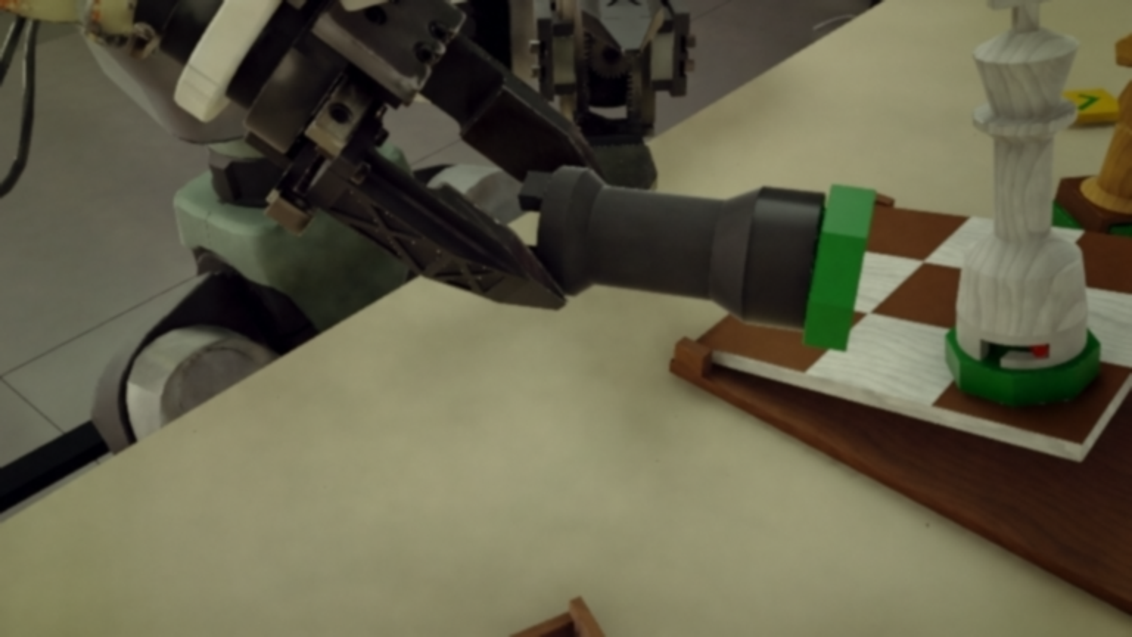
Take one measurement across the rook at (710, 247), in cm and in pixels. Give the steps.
Actual size ~ 7.8 cm
Edges: (538, 222), (813, 262)
Size in pixels = sqrt((813 - 538)**2 + (262 - 222)**2) = 278 px
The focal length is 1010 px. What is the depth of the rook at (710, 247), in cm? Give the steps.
Distance from the camera = focal length * actual size / size in pixels = 1010 * 7.8 / 278 = 28.3 cm
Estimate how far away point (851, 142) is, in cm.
57.1
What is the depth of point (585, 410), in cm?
39.4
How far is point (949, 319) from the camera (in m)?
0.384
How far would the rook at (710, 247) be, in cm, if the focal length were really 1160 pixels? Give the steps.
Distance from the camera = focal length * actual size / size in pixels = 1160 * 7.8 / 278 = 32.5 cm
